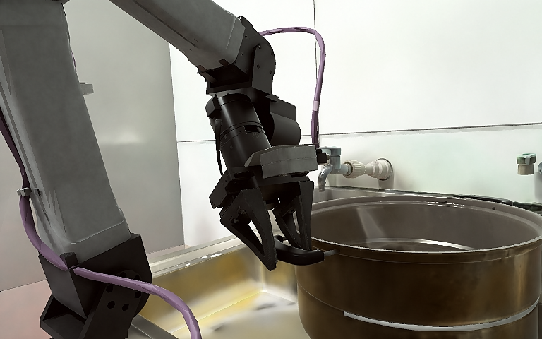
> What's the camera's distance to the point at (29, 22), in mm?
261 millimeters
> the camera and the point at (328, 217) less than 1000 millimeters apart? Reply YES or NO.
YES
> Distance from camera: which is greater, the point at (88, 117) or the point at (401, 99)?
the point at (401, 99)
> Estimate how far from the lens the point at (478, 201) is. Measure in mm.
563 millimeters
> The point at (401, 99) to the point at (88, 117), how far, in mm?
692 millimeters
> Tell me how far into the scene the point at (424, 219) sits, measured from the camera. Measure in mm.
624 millimeters
